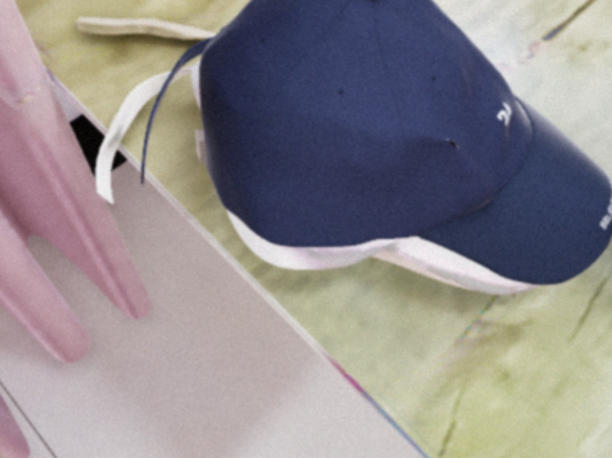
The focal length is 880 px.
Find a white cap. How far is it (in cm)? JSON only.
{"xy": [469, 270], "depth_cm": 55.1}
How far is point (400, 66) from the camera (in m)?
0.50
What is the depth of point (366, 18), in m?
0.50
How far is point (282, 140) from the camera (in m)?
0.50
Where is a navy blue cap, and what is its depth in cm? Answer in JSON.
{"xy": [285, 96], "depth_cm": 49.7}
